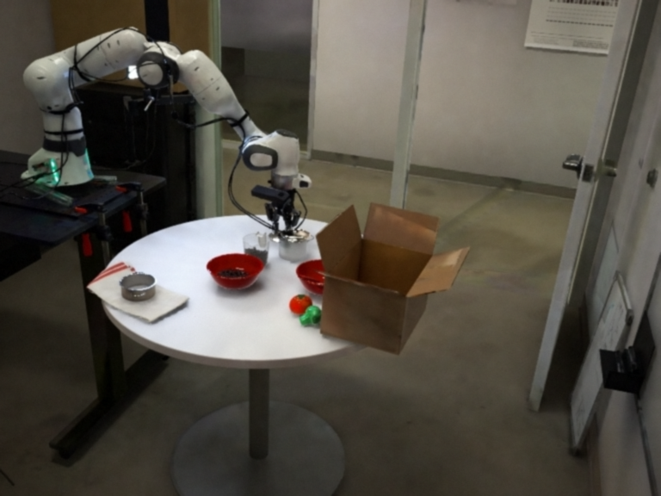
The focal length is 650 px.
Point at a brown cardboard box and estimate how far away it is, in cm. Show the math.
Position in the image: (377, 308)
Opposite edges: (321, 259), (439, 291)
Size in the image = sqrt((439 - 321)^2 + (291 - 259)^2) = 122 px
True size ≈ 29.7 cm
Distance = focal length * true size / size in the image = 650 * 29.7 / 122 = 158.2 cm
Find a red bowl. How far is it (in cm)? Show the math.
Position in the image: (242, 282)
Opposite edges: (208, 271), (260, 271)
Size in the image = 260 - 208 = 52 px
True size ≈ 14.6 cm
Distance = focal length * true size / size in the image = 650 * 14.6 / 52 = 182.5 cm
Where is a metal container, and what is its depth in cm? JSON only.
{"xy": [146, 281], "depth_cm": 179.3}
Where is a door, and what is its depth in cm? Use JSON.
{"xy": [608, 96], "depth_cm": 202.9}
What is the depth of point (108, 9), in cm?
315.2
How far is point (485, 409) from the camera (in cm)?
256.0
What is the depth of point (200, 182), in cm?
376.0
